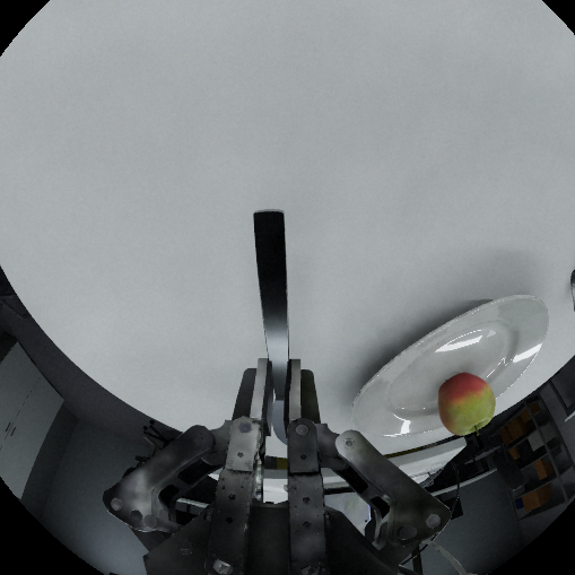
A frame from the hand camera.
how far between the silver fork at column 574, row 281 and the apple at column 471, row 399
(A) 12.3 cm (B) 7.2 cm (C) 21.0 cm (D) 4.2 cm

C

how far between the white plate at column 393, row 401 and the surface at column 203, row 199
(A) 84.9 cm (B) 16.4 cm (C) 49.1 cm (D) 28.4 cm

D

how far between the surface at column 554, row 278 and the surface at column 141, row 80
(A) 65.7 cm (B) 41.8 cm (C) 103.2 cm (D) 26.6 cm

B

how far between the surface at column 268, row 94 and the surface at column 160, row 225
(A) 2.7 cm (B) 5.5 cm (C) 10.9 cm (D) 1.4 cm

C

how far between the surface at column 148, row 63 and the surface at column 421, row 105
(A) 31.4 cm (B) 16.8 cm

B

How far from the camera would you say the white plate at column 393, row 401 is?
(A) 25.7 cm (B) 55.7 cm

A

